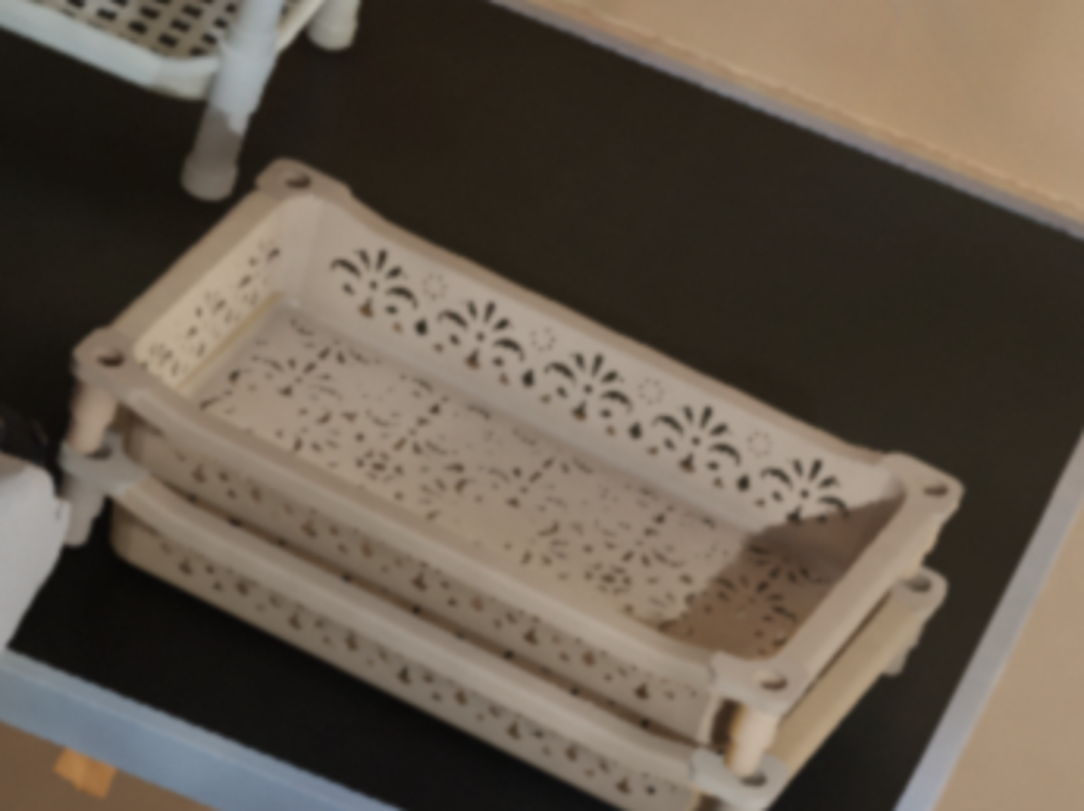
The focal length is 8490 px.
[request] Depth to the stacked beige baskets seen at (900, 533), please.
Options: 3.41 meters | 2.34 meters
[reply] 3.41 meters
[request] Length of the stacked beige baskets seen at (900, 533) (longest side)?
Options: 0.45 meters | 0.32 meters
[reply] 0.32 meters
